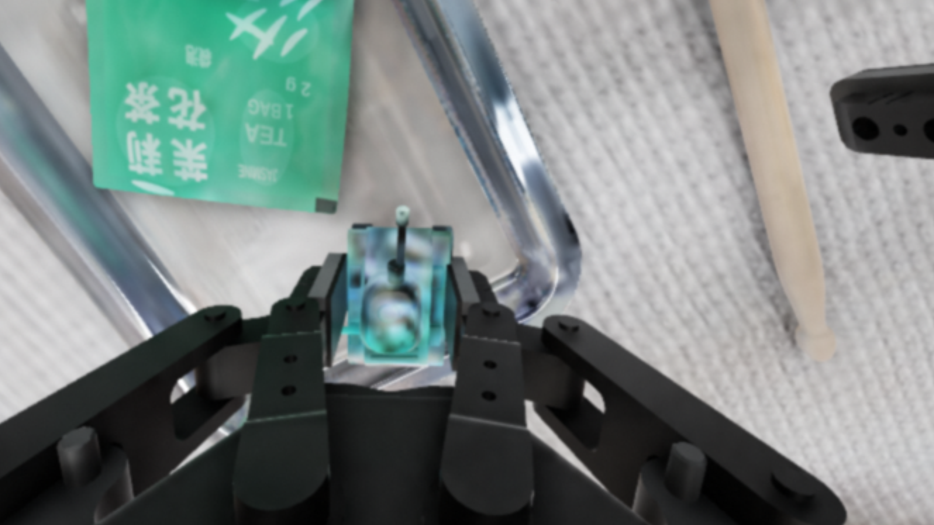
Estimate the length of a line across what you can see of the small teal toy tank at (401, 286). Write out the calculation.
Physical size ≈ 3.2 cm
Edge pixels: (347, 283), (445, 289)
Size in the image = √((445 − 347)² + (289 − 283)²) = 98 px
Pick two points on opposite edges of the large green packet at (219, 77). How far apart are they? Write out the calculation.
Physical size ≈ 10.0 cm
Edge pixels: (88, 63), (347, 92)
Size in the image = √((347 − 88)² + (92 − 63)²) = 261 px
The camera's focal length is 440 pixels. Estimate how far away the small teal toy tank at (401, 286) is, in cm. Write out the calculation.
Distance = focal length × physical size / size in the image = 440 × 3.2 / 98 = 14.4 cm
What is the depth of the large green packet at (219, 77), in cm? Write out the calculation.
Distance = focal length × physical size / size in the image = 440 × 10.0 / 261 = 16.9 cm
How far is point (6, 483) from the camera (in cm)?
6.2
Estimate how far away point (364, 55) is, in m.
0.173
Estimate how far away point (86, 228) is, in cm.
17.7
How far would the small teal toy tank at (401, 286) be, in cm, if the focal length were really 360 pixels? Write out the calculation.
Distance = focal length × physical size / size in the image = 360 × 3.2 / 98 = 11.8 cm
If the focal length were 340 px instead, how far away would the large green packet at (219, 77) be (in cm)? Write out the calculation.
Distance = focal length × physical size / size in the image = 340 × 10.0 / 261 = 13.0 cm
